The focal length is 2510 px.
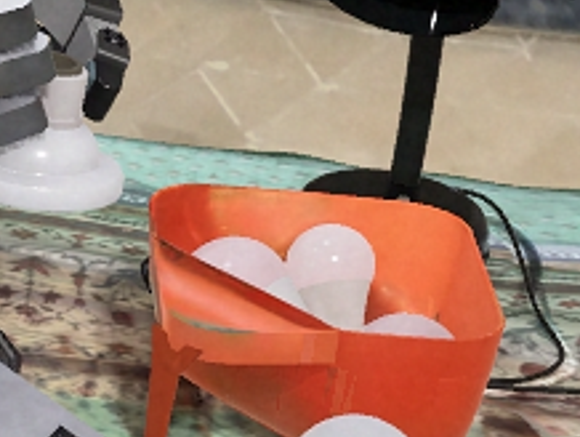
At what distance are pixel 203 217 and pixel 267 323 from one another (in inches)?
7.93

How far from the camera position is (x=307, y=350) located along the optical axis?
1.51 meters

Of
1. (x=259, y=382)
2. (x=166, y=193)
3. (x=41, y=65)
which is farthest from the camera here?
(x=166, y=193)

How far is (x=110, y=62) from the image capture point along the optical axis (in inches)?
54.20

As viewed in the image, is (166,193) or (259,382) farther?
(166,193)

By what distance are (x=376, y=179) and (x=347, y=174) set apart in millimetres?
24

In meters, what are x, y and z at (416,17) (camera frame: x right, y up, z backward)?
(0.091, 0.144, -1.802)

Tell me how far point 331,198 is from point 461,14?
0.18 meters

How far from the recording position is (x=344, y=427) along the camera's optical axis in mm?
1468

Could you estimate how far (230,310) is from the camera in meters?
1.52

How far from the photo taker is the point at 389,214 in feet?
5.61

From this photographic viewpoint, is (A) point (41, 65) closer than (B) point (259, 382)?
Yes

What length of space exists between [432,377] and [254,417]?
0.14 metres

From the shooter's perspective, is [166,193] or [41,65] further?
[166,193]

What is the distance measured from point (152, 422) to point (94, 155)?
247 millimetres

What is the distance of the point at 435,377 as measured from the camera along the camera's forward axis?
60.03 inches

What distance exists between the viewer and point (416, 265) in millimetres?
1715

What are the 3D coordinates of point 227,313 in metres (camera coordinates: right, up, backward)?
(-0.038, -0.057, -1.519)

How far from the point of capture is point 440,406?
5.041 ft

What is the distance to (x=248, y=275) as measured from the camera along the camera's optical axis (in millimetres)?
1624

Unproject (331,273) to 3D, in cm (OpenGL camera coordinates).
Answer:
(2.7, -3.6, -165.2)

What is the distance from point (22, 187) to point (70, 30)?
136 millimetres

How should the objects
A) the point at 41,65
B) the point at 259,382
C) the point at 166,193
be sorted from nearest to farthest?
1. the point at 41,65
2. the point at 259,382
3. the point at 166,193
